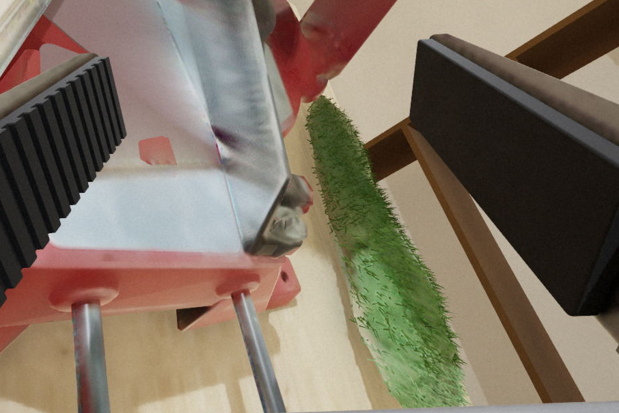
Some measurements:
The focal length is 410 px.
| forward gap from the gripper tips along the gripper's axis to point <441, 347> | 10.3 centimeters |
| side offset from the gripper to point <364, 20> | Right: 9.0 centimeters |
| point <441, 347> left-right relation to gripper | Right |
| end effector approach distance point <364, 20> | 28.5 centimeters |
